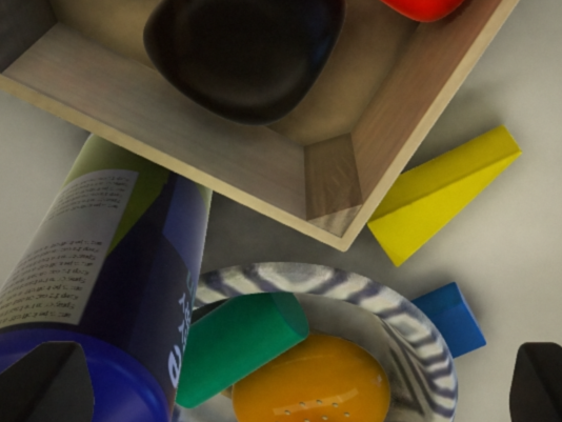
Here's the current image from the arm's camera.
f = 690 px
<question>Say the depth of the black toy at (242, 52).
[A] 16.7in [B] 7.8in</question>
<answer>[B] 7.8in</answer>
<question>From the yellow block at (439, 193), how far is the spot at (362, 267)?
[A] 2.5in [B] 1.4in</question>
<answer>[A] 2.5in</answer>
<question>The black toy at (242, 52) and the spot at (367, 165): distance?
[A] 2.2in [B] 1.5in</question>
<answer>[A] 2.2in</answer>
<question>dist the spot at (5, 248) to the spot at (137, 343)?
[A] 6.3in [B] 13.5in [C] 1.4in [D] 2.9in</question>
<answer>[A] 6.3in</answer>
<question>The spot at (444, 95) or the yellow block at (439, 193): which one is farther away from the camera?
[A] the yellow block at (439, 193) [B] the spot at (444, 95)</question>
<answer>[A] the yellow block at (439, 193)</answer>
